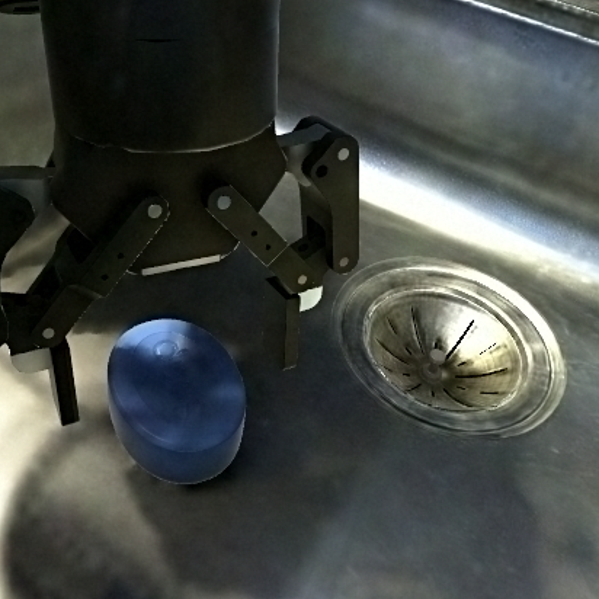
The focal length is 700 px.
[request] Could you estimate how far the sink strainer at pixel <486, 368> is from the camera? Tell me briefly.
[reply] It's roughly 401 mm from the lens.
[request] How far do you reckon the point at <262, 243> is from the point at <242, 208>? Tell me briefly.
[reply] 17 mm or so.
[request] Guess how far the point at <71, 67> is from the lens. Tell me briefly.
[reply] Somewhere near 196 mm.
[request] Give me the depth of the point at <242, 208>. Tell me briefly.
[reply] Approximately 244 mm.
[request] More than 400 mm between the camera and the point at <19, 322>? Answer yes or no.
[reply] No
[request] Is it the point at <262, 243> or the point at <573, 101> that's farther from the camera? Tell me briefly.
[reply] Farther: the point at <573, 101>
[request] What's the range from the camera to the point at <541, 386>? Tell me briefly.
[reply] I'd say 373 mm.
